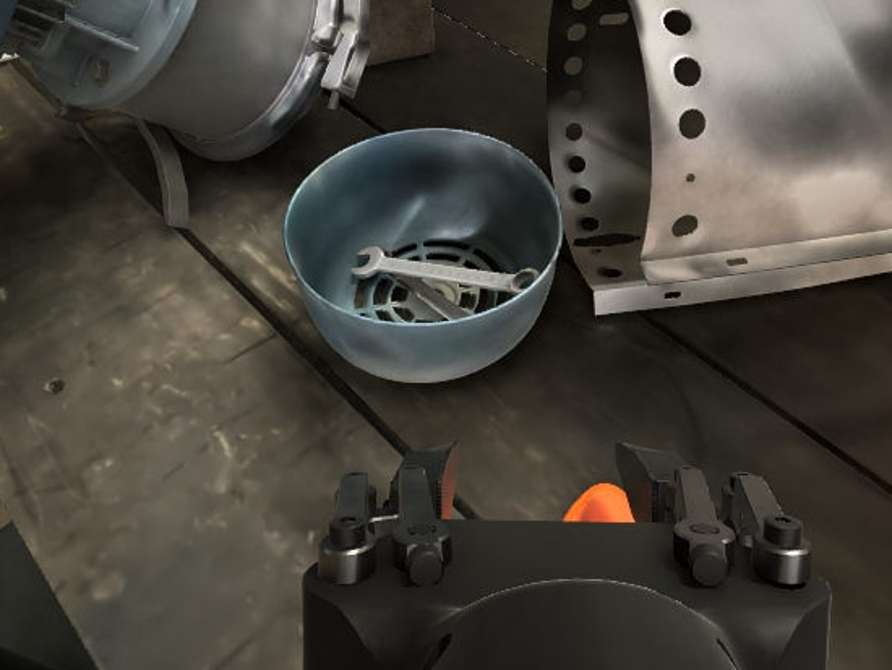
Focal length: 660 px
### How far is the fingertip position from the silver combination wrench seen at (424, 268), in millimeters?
160

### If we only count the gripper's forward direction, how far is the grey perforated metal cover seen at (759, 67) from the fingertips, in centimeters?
4.5

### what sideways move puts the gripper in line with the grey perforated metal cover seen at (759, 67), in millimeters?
right: 92

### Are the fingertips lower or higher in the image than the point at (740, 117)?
lower

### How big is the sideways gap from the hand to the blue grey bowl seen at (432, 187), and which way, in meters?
left: 0.057

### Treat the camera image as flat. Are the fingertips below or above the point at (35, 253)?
below

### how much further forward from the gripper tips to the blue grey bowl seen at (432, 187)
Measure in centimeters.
18.0

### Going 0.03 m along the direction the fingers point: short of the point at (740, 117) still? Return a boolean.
true

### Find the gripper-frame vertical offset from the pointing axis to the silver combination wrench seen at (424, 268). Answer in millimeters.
up: 62

